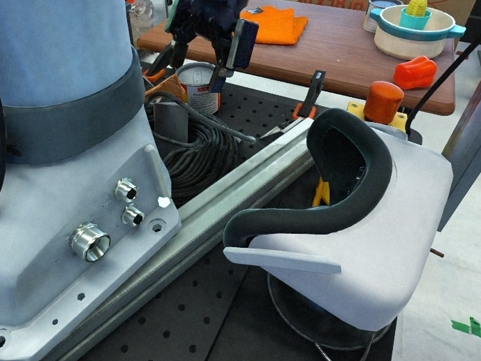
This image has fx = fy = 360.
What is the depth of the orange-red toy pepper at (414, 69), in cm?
59.1
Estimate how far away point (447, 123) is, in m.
1.74
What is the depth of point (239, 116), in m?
0.54
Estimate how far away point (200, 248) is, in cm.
34.7
